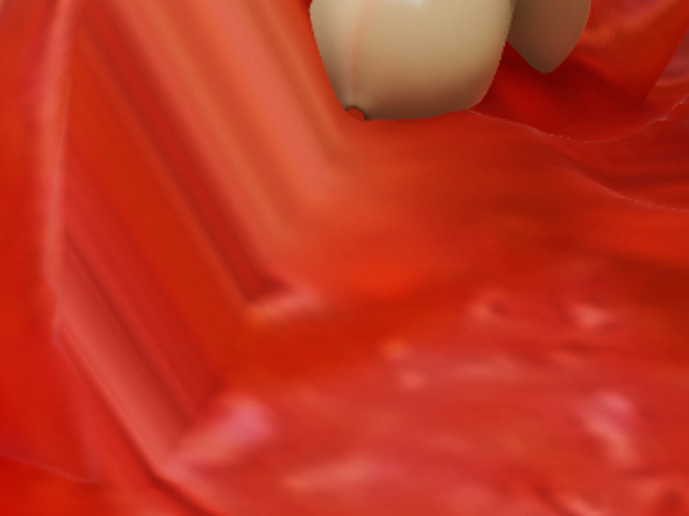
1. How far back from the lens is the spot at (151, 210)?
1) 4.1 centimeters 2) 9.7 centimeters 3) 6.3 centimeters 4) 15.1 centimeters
4) 15.1 centimeters
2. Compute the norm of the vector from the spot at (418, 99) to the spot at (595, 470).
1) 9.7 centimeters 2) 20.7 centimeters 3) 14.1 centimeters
1) 9.7 centimeters
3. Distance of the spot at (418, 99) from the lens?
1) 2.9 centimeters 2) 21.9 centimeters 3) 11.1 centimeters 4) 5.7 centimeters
2) 21.9 centimeters
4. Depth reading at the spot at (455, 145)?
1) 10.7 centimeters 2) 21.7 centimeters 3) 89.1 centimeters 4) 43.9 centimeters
2) 21.7 centimeters
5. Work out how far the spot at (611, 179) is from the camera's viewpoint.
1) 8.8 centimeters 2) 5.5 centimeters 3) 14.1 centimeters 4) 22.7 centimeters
4) 22.7 centimeters
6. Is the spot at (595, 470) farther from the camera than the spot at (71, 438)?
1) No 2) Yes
2) Yes
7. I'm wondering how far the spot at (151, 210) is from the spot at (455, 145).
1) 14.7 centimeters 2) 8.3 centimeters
2) 8.3 centimeters
